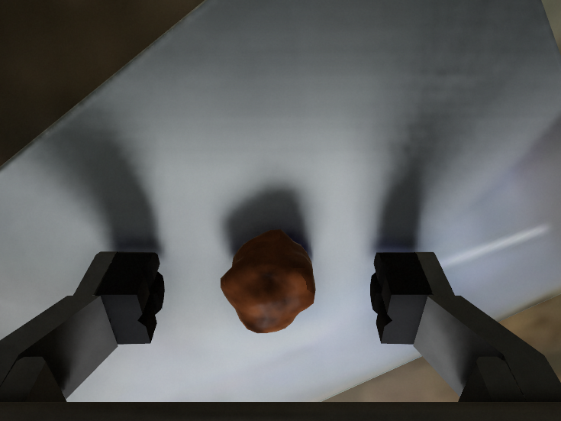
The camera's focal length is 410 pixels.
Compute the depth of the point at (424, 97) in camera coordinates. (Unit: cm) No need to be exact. about 10cm
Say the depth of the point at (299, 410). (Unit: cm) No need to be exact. about 6cm
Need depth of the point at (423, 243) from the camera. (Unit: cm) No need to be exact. about 12cm
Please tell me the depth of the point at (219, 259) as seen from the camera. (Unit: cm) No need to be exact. about 12cm
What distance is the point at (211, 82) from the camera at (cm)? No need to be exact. about 10cm
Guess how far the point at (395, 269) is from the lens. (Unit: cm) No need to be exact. about 10cm
